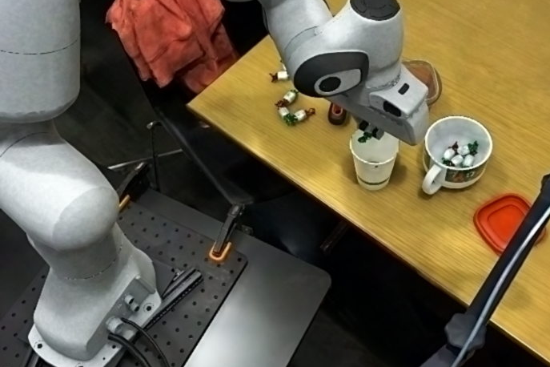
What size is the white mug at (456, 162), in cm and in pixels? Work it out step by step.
True size ≈ 13.4 cm
Endpoints: (456, 188), (458, 115)
Size in the image = sqrt((458 - 456)^2 + (188 - 115)^2) = 73 px
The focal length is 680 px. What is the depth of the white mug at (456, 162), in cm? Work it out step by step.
Depth = focal length * true size / size in the image = 680 * 13.4 / 73 = 124.8 cm
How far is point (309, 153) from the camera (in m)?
1.34
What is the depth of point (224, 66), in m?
1.75
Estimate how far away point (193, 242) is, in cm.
116.9
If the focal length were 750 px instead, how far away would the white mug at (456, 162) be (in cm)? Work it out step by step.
Depth = focal length * true size / size in the image = 750 * 13.4 / 73 = 137.7 cm
